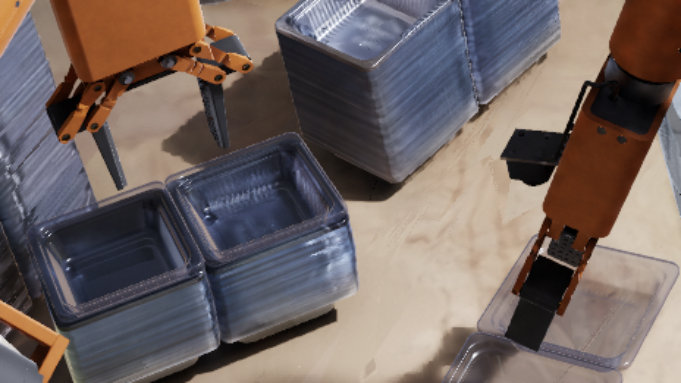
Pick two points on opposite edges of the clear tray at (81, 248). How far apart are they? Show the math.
Actual size: about 20.8 cm
Edges: (41, 275), (323, 170)
Size in pixels = sqrt((323 - 41)^2 + (275 - 170)^2) = 301 px
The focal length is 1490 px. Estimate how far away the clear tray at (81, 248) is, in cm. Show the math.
Depth = focal length * actual size / size in pixels = 1490 * 20.8 / 301 = 103.0 cm
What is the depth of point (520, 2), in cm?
116.3
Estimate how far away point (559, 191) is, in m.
0.81
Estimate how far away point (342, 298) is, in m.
1.04
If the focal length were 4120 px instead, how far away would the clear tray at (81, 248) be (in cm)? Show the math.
Depth = focal length * actual size / size in pixels = 4120 * 20.8 / 301 = 284.7 cm
